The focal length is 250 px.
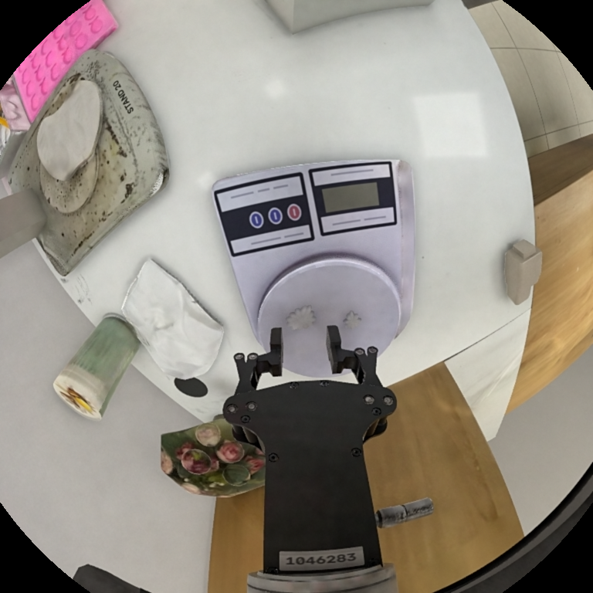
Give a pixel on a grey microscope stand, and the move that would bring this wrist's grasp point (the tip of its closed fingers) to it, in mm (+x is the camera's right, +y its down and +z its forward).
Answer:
(73, 238), offset (-245, -93, 7)

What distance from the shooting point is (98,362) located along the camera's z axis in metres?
0.200

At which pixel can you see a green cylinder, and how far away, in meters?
(78, 388), 0.164 meters

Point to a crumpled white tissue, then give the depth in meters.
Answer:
(161,316), 0.244 meters

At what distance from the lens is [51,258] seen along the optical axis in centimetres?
19.3

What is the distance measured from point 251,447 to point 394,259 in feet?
0.872

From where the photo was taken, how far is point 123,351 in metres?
0.239

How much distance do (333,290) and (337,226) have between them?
2.12 inches

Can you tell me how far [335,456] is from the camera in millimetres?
91

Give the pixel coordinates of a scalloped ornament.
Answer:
(306, 313)

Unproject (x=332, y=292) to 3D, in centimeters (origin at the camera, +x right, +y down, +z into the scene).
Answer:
(3.0, -0.4, 20.8)

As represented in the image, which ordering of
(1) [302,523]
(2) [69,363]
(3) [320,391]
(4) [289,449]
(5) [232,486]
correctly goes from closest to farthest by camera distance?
(1) [302,523] < (4) [289,449] < (3) [320,391] < (2) [69,363] < (5) [232,486]

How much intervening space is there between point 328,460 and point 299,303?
0.139 meters

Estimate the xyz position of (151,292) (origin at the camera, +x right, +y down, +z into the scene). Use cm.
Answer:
(-15.1, -0.4, 23.0)

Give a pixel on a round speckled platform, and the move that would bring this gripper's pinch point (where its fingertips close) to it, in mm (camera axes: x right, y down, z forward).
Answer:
(82, 189), offset (-211, -133, -19)

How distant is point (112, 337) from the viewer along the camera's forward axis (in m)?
0.232

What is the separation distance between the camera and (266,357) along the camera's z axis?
0.155m

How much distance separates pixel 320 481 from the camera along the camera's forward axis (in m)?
0.082

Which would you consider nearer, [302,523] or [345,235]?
[302,523]

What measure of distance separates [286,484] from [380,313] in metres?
0.174

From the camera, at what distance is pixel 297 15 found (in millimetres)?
94

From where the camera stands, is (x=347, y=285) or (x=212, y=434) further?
(x=212, y=434)
